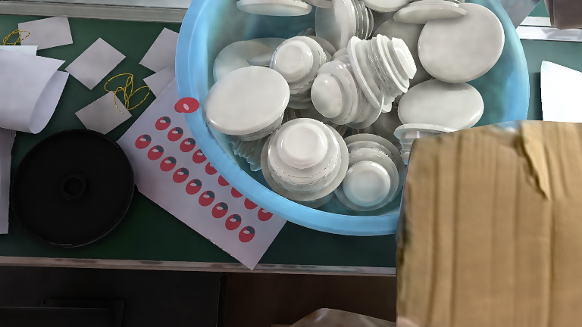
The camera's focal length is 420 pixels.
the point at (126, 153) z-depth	515 millimetres
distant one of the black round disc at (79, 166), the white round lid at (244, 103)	The black round disc
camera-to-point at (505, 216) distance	384 millimetres
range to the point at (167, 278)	935 millimetres
